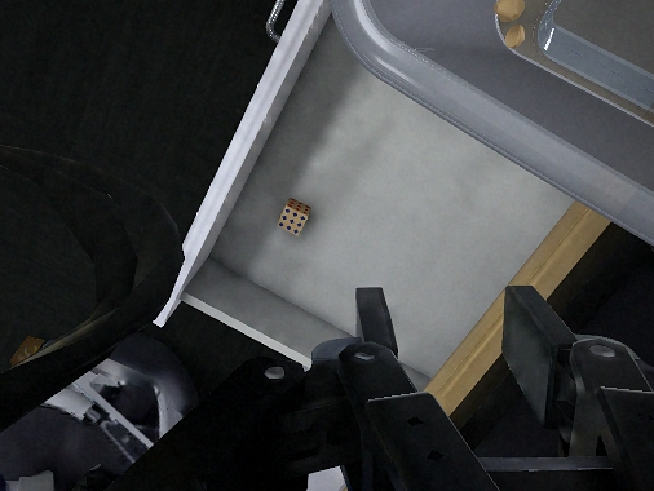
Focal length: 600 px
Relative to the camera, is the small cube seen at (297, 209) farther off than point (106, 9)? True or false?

false

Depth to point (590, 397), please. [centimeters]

The depth is 10.6 cm.

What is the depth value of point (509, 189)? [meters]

I'd say 0.671 m.

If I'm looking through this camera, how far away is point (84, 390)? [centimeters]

About 131.7 cm from the camera.

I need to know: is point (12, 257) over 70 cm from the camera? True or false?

true

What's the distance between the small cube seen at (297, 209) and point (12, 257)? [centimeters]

About 126.5 cm apart.

